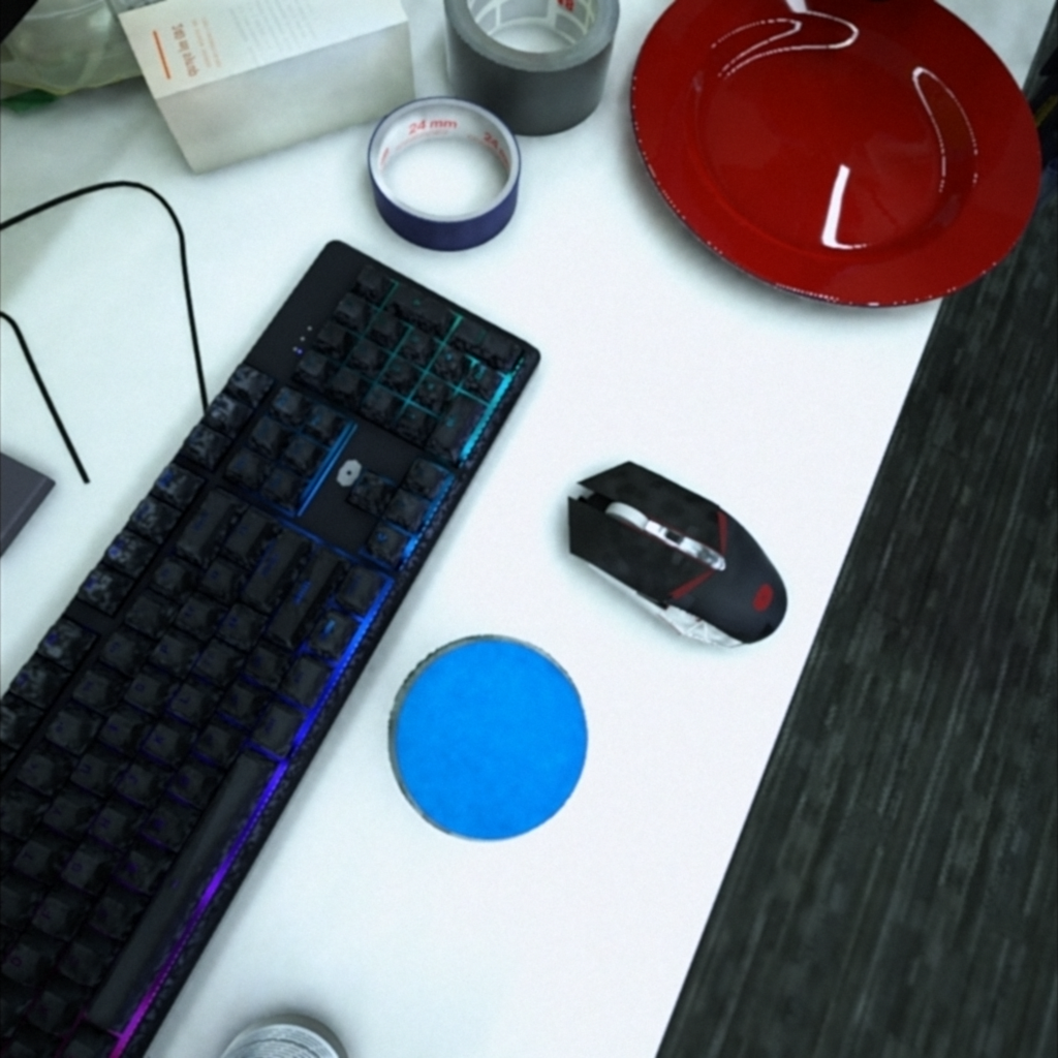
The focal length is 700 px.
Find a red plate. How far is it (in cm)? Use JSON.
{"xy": [816, 209], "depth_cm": 44.0}
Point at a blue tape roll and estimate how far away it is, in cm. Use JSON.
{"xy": [403, 125], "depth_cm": 41.3}
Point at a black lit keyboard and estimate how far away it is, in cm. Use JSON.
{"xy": [266, 506], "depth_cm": 34.4}
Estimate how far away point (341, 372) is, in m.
0.354
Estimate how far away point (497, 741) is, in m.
0.217
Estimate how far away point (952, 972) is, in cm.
101.4
